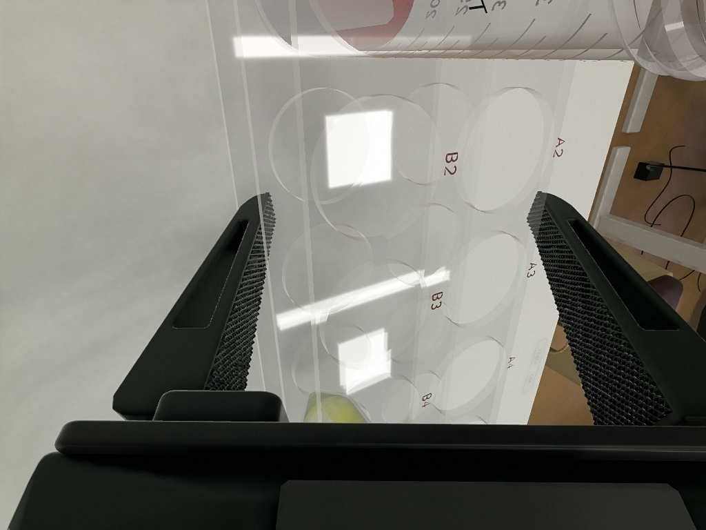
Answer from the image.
The additional distance from the camera to pixel (519, 326), beyond pixel (665, 459), is 214 mm.
Between pixel (38, 24) and pixel (136, 347), the one that comes first in depth is pixel (38, 24).
From the camera's viewpoint, the closer of pixel (282, 406) and pixel (522, 347) is pixel (282, 406).
The camera depth at pixel (78, 358) is 145 mm.
